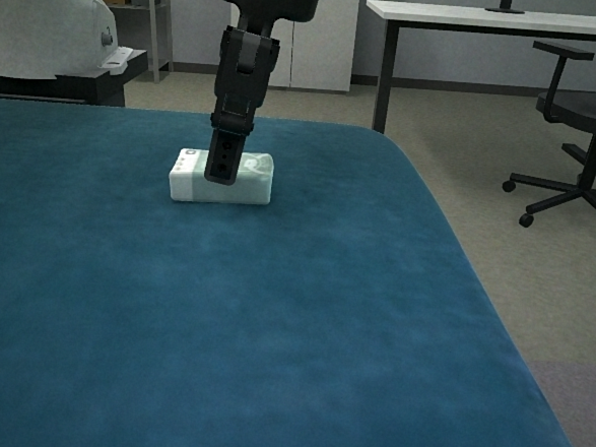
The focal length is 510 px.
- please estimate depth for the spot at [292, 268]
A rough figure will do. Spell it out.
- thirty-one centimetres
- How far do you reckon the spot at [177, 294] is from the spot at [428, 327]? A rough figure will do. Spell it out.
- fourteen centimetres
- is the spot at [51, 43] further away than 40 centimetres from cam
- yep
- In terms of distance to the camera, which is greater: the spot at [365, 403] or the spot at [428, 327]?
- the spot at [428, 327]
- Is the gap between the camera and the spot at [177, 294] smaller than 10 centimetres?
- nope
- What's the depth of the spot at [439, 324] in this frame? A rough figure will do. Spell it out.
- twenty-seven centimetres
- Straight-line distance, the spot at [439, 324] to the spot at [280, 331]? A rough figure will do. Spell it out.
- nine centimetres
